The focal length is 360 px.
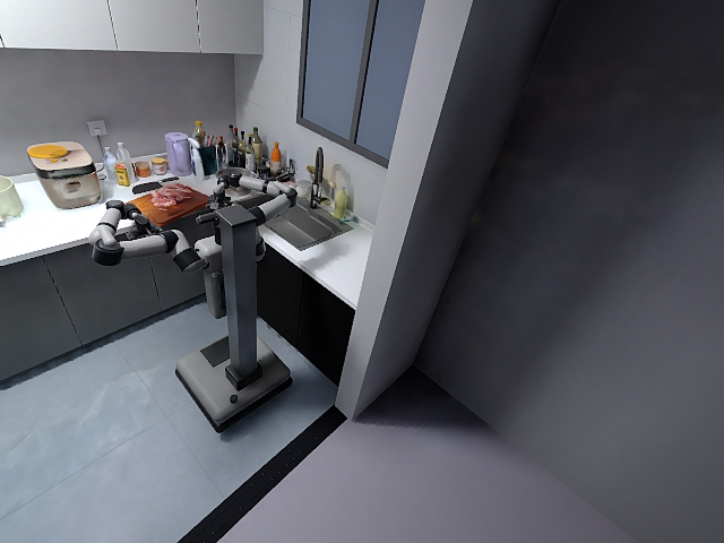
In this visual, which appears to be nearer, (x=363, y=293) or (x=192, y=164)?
(x=363, y=293)

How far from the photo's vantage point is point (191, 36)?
2.03 m

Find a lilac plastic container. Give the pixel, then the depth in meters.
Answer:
(181,160), 2.386 meters

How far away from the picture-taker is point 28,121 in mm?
1978

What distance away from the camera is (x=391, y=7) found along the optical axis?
1.70 meters

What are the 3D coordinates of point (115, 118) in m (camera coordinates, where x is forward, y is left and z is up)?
(2.268, 1.530, 0.953)

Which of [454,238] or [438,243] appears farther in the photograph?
[454,238]

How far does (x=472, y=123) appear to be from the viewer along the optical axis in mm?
1278

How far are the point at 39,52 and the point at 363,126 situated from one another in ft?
5.59

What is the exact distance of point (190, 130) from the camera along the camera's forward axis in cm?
265.1

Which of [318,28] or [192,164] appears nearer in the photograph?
[318,28]

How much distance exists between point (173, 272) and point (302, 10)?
1.73 meters

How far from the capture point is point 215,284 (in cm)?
162.9

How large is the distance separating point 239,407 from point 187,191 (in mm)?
1309

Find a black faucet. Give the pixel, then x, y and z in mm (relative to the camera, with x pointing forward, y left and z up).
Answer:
(320, 160), at (2061, 233, 630)

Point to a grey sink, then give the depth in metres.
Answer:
(308,231), 2.515 metres

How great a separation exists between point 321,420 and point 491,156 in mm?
1664

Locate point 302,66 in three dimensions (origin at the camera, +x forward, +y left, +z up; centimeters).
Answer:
(217.6, 35.4, 122.5)

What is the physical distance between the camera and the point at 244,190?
2360 mm

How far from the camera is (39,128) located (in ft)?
6.64
